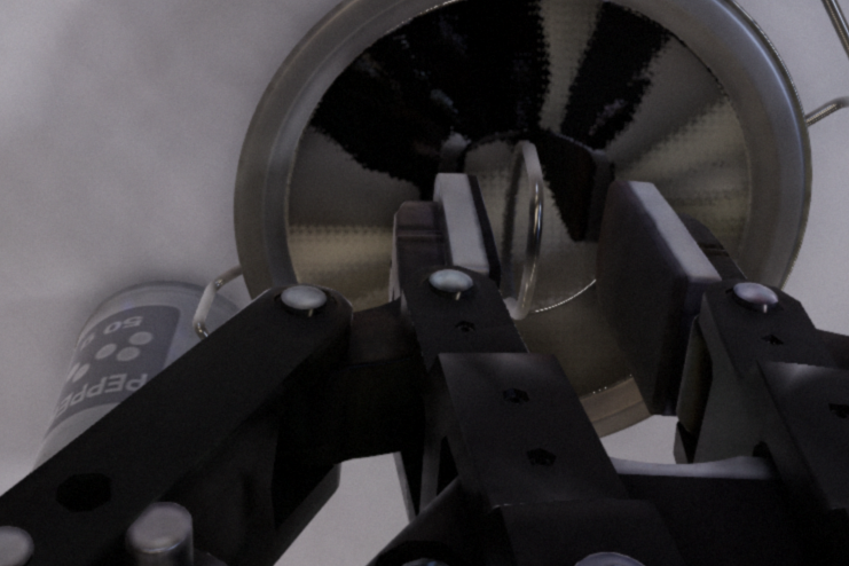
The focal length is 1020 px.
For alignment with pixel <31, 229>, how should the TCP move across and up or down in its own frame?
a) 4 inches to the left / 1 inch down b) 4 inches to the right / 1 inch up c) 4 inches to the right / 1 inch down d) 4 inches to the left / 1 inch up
a

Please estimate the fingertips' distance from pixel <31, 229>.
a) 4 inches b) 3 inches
a

